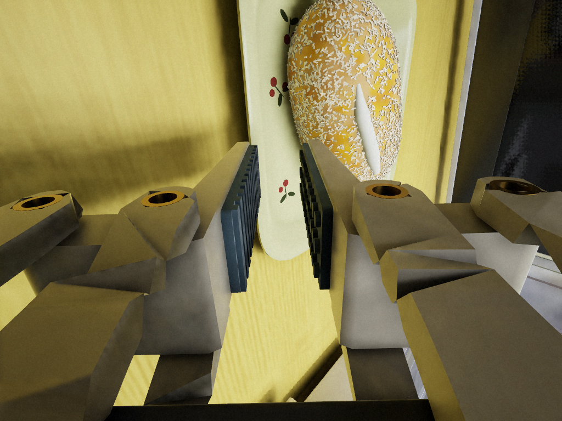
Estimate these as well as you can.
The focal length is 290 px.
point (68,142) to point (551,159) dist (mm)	396
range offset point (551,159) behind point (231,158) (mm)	213
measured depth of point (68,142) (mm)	92
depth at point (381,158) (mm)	155
